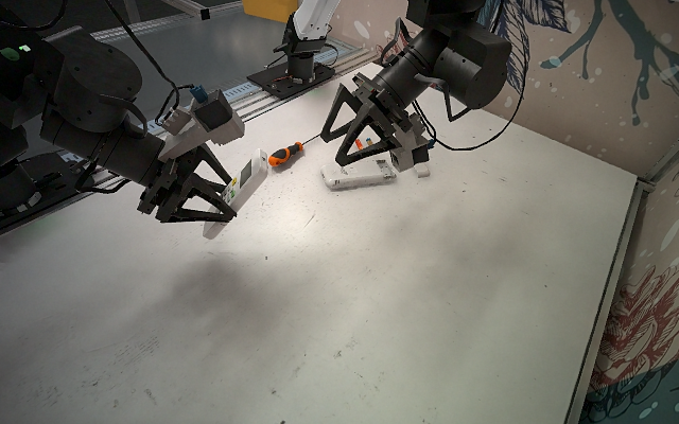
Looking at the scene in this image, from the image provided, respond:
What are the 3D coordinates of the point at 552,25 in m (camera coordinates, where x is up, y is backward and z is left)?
(0.402, -0.769, -0.459)

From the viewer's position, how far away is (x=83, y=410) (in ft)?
1.200

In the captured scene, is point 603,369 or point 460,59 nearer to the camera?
point 460,59

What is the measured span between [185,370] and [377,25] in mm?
989

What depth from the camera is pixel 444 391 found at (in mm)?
413

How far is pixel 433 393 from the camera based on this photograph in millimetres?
410

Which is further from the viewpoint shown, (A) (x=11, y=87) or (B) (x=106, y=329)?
(B) (x=106, y=329)

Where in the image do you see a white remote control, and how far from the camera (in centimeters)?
[250, 181], 41.6 centimeters

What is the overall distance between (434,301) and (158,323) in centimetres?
35.8

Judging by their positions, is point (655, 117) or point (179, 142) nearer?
point (179, 142)

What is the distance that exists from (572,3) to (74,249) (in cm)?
99.8

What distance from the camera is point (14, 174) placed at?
0.492 m

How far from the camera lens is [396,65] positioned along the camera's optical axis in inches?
17.19

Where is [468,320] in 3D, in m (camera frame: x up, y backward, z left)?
(-0.146, -0.480, -0.173)

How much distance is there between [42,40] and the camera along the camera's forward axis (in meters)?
0.282

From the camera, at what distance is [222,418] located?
0.373 metres

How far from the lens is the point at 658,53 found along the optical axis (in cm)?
68.4

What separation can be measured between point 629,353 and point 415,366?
0.941 feet
